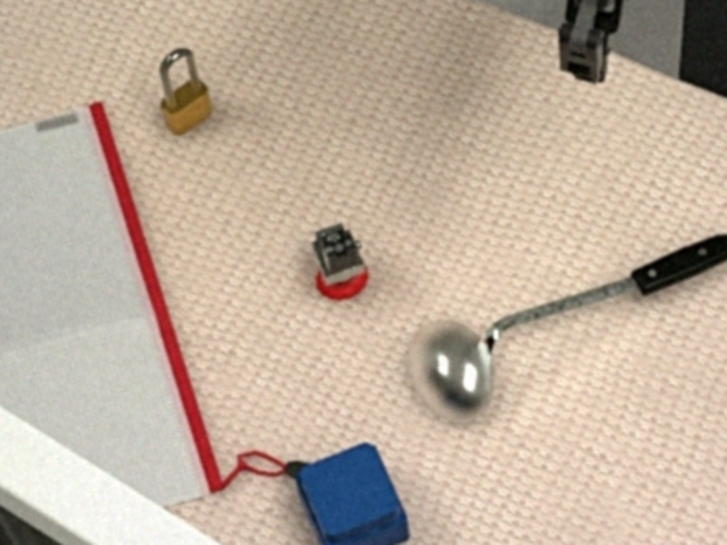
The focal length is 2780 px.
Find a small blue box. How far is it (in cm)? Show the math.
Position in the image: (366, 511)
Opposite edges: (309, 521), (393, 488)
Apparent size = sqrt((393 - 309)**2 + (521 - 488)**2) = 90 px
Physical size ~ 6.3 cm
Depth = focal length * physical size / apparent size = 2780 * 6.3 / 90 = 194.6 cm
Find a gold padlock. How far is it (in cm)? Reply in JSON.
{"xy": [182, 110], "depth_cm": 200.1}
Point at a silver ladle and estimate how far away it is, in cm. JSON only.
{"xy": [441, 345], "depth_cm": 191.1}
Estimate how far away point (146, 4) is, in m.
2.079
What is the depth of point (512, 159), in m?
2.008
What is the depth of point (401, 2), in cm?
207.1
